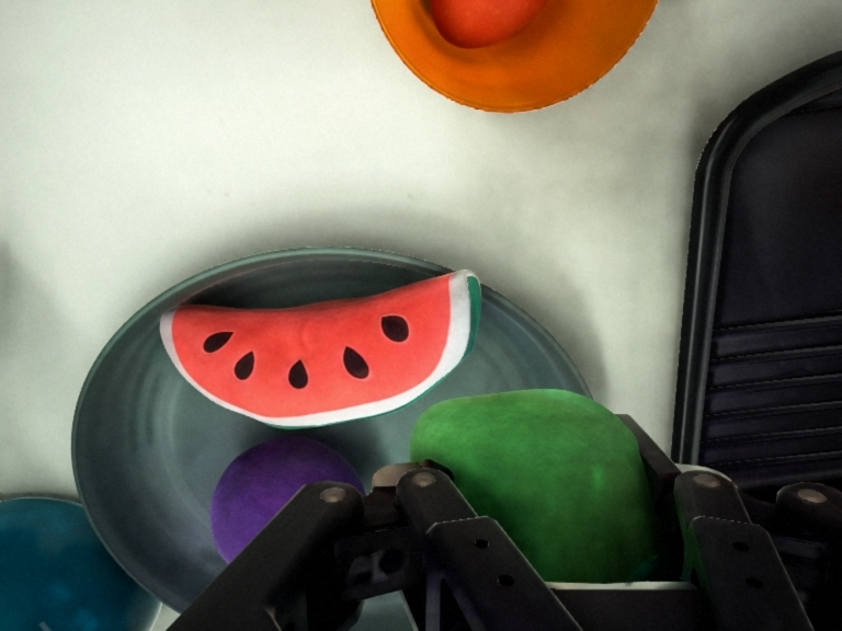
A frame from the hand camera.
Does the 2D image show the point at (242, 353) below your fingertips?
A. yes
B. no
B
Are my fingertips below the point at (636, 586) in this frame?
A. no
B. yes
A
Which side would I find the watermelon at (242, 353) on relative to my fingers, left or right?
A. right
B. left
B
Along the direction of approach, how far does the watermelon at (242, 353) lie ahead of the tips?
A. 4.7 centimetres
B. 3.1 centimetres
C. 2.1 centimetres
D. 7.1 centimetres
D
